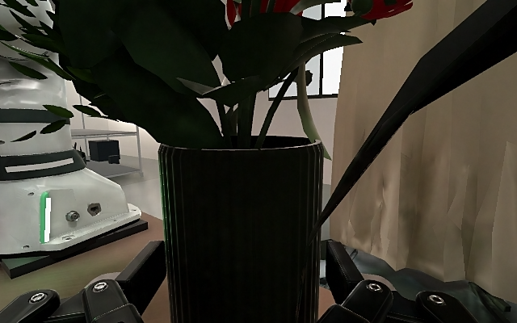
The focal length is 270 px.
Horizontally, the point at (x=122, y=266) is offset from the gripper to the left.
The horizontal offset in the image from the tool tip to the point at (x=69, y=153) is 30.5 cm left.
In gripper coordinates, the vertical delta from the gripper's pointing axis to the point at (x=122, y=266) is 14.2 cm down.
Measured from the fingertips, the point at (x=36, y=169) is 39.2 cm away.
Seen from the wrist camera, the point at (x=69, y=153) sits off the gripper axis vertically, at 1.1 cm up.
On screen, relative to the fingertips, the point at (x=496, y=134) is higher.
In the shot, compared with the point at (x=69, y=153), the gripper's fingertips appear lower.
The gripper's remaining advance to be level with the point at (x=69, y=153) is 27.1 cm.
